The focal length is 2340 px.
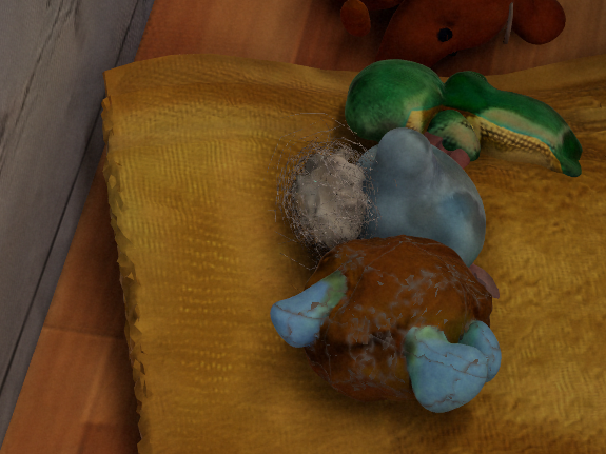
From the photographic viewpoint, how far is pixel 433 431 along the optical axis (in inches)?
23.85

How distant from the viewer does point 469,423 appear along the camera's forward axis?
0.607 metres

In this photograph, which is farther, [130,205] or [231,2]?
[231,2]

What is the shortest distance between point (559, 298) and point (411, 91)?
0.072 metres

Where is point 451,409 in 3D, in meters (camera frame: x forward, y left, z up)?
(0.587, -0.037, -0.046)

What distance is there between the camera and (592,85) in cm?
70.1

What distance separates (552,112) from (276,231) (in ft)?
0.282

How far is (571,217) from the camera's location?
648 millimetres

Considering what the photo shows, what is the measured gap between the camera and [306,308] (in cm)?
59.7

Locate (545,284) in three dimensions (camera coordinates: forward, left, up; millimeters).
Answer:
(633, -66, -16)

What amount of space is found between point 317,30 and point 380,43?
0.029 meters

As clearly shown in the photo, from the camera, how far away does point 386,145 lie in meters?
0.616

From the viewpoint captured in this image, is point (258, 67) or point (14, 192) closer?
point (14, 192)

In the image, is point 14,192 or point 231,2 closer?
point 14,192

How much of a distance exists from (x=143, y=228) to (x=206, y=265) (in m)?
0.020

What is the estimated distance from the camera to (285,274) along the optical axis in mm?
636

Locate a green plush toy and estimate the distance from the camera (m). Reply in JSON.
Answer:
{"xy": [536, 127], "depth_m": 0.653}

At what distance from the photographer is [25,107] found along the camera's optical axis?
2.069ft
